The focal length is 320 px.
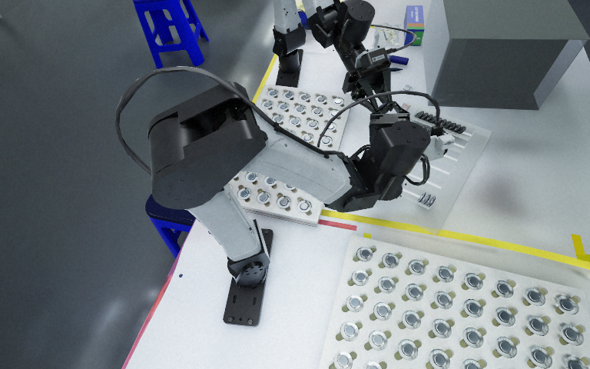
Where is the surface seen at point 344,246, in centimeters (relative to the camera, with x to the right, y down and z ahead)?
(10.5, 13.2, 67.4)

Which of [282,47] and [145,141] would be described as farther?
[145,141]

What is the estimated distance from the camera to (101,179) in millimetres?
1825

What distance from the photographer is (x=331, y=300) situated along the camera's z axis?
61.4cm

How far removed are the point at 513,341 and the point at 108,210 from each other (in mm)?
1800

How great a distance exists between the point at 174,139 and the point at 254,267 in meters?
0.287

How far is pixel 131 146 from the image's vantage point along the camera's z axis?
1.953 m

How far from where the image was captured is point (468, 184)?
28.79 inches

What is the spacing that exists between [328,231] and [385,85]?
0.334 metres

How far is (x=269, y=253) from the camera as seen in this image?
2.188ft

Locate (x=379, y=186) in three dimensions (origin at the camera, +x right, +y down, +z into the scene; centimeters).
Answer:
(13.2, 0.3, 49.7)

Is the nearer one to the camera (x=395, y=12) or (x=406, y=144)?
(x=406, y=144)

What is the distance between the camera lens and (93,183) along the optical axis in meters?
1.814

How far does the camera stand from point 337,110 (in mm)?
865

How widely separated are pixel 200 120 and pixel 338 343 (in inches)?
16.99

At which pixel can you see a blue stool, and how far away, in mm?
[187,38], 2212 mm

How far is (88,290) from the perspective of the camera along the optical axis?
4.771 ft

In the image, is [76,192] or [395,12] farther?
[76,192]

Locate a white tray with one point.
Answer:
(399, 274)
